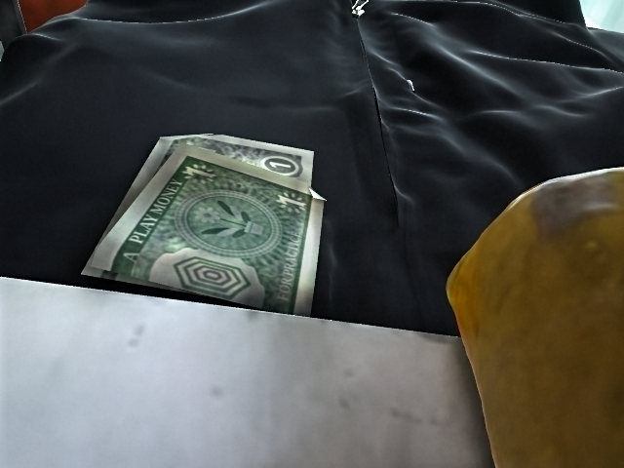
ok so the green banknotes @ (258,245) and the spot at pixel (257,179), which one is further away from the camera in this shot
spot at pixel (257,179)
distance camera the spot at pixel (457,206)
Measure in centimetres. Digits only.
19.2
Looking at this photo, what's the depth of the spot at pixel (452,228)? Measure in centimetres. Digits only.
18.3
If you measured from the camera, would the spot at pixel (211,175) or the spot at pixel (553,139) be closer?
spot at pixel (211,175)
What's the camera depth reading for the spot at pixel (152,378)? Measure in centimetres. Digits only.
11.0
